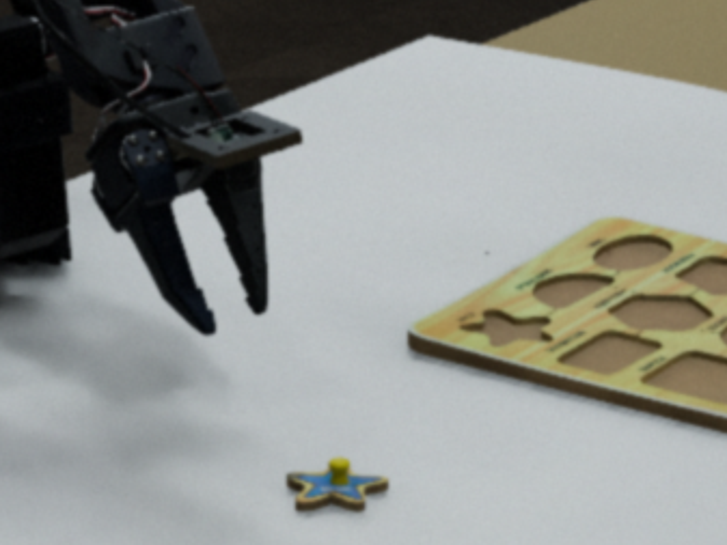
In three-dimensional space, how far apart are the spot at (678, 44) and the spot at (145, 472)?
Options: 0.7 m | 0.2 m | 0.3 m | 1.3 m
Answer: 0.7 m
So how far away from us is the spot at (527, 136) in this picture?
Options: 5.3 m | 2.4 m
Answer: 2.4 m
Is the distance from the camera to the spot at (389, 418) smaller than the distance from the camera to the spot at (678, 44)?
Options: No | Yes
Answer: Yes
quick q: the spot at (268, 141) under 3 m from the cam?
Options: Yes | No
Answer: Yes
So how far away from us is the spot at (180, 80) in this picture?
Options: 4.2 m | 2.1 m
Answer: 2.1 m
